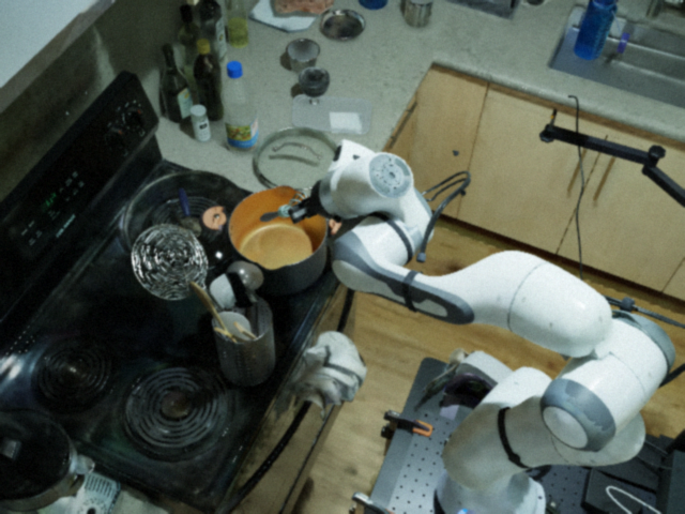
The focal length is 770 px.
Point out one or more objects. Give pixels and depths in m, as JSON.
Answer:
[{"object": "whisk", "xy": [279, 213], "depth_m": 1.540}, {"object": "clear cooking oil bottle", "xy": [240, 140], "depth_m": 2.065}, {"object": "clear plastic lid", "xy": [334, 109], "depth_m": 2.214}, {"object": "metal cup", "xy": [301, 60], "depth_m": 2.231}, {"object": "steel utensil holder", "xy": [236, 357], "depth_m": 1.560}]

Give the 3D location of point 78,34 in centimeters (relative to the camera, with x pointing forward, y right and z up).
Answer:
(110.2, -37.8, 31.8)

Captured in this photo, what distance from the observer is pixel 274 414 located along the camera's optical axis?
1.72 metres

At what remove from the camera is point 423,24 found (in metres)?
2.42

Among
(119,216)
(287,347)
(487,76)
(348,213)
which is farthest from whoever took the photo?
(487,76)

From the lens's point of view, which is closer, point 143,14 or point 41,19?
point 41,19

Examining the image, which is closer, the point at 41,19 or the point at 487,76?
the point at 41,19

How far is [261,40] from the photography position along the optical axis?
2387 millimetres

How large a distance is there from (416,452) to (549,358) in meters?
1.19

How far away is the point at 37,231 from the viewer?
1.63m

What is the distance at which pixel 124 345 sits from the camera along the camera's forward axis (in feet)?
5.62

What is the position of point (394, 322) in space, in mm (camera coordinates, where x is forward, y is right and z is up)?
(2815, 190, -241)

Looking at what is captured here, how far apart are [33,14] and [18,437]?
0.69 metres

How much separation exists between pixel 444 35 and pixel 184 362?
1.35 meters

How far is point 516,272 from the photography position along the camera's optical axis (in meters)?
1.05

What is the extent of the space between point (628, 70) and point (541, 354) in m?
1.01

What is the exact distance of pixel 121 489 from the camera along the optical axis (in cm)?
156.9

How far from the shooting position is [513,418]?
1.23 m
